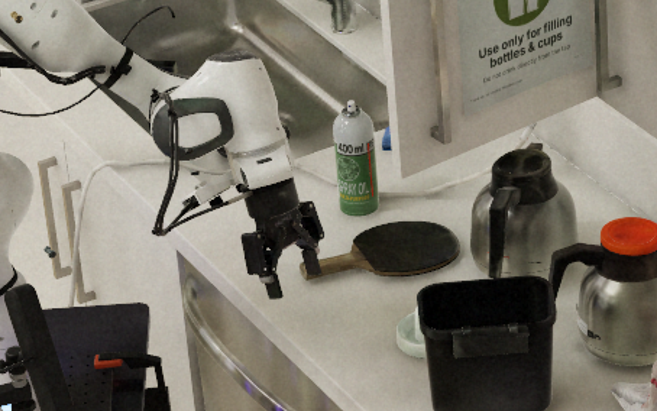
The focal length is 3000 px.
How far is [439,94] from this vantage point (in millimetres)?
3839

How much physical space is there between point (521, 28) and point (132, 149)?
1226 millimetres

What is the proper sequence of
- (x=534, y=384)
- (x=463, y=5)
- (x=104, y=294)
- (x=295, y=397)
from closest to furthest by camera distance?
(x=463, y=5) < (x=534, y=384) < (x=295, y=397) < (x=104, y=294)

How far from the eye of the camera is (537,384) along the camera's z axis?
4.200 metres

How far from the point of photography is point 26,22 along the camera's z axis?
13.321 ft

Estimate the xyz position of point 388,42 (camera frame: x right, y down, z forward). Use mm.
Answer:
(76, -206, 3801)

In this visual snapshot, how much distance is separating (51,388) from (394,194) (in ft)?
4.053

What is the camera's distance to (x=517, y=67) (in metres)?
3.937

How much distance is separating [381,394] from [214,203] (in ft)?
1.231

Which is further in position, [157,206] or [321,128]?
[321,128]

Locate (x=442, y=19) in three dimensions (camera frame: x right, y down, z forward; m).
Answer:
(0.143, -0.234, 3.785)

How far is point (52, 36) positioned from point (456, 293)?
683 millimetres

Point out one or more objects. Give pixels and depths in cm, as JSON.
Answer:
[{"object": "white cabinet", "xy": [643, 28], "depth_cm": 387.7}, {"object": "steel coffee pot", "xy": [636, 321], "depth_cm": 427.6}, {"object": "black bin", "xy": [476, 350], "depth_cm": 413.9}]

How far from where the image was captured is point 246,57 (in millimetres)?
4130

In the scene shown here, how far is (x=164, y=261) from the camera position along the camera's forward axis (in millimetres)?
4855

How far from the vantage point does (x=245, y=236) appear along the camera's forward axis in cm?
415.8

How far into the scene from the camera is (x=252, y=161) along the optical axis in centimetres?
413.4

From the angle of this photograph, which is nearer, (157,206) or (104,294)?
(157,206)
